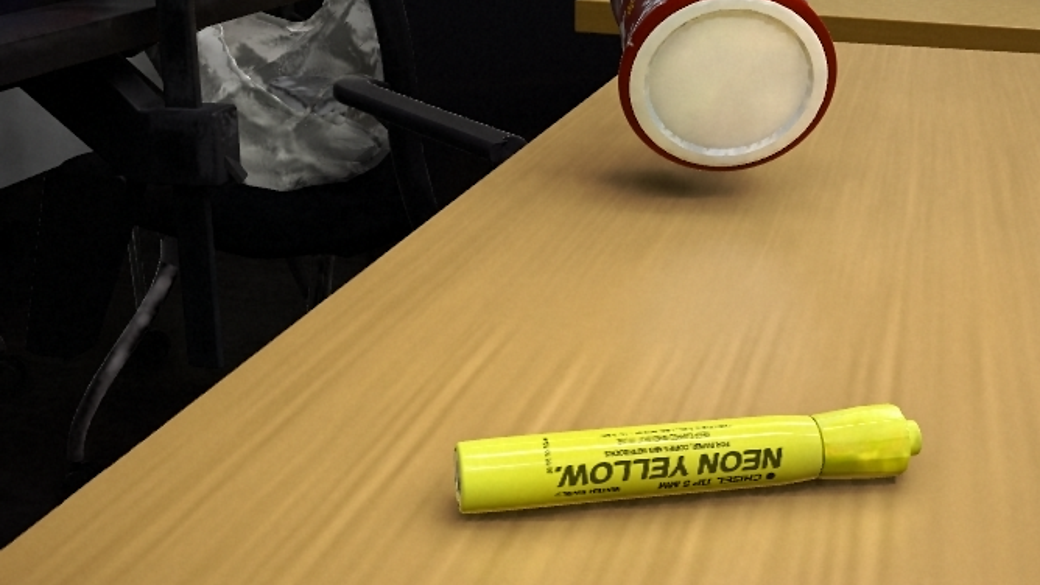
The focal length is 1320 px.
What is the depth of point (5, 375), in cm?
211.8
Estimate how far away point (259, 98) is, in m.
1.581
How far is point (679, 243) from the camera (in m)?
0.534
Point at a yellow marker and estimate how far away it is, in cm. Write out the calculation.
Location: (514, 459)
Opposite edges: (454, 478), (822, 445)
Apparent size = √((822 - 454)² + (478 - 445)²) = 369 px
True size ≈ 9.2 cm
Distance from the camera = focal length × true size / apparent size = 1320 × 9.2 / 369 = 32.9 cm
